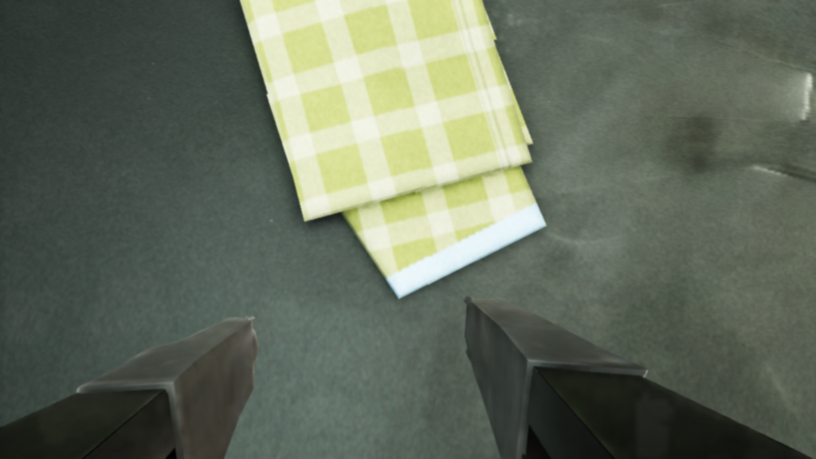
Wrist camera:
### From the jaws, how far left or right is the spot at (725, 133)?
21.7 centimeters right

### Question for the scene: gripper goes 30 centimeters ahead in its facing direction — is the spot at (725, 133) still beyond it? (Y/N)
N

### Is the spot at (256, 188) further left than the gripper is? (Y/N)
Y

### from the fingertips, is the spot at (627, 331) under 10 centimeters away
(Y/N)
N

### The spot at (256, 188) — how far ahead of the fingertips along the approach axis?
~19.3 centimeters

